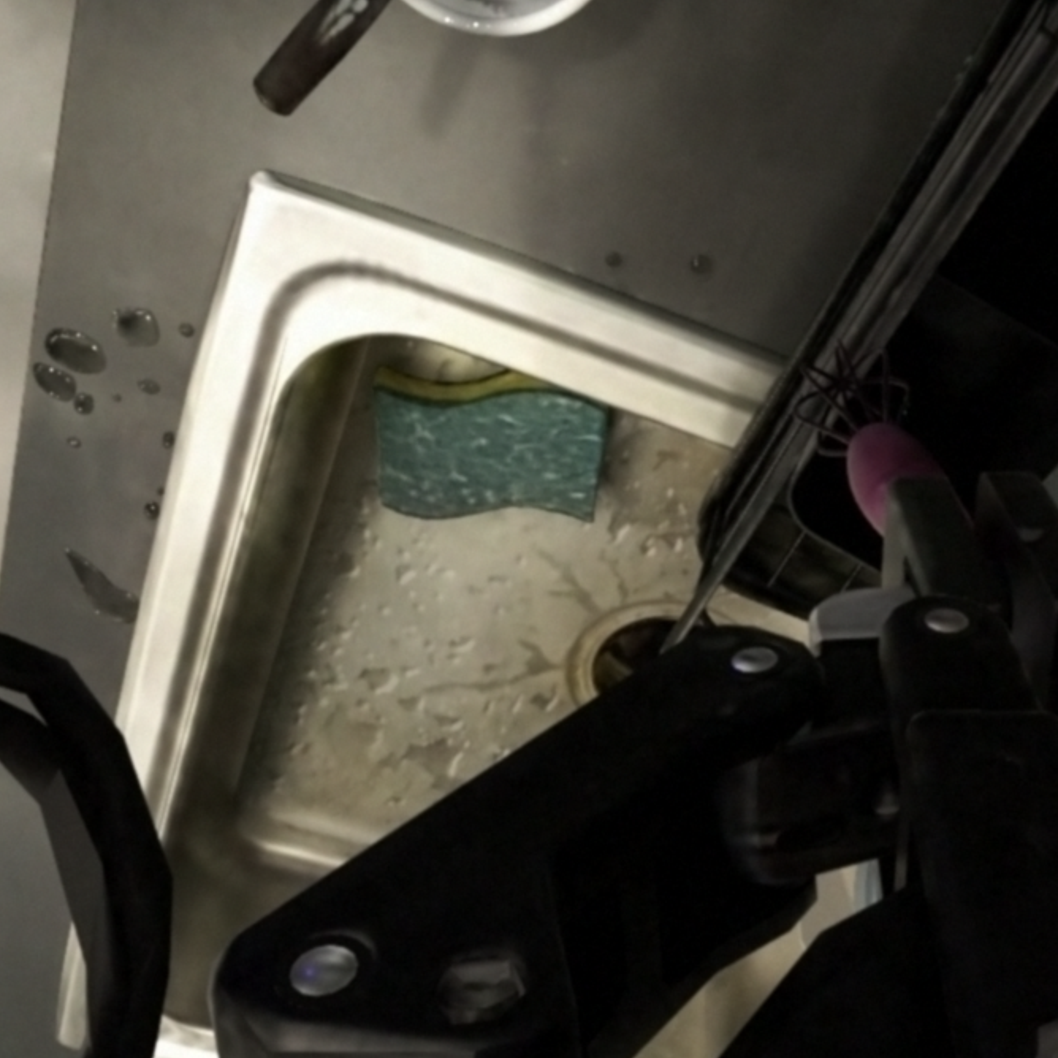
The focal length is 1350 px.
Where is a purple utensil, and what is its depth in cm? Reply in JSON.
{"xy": [884, 455], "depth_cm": 20.4}
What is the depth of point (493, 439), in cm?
64.8
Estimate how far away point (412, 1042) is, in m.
0.08
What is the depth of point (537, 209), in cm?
47.2
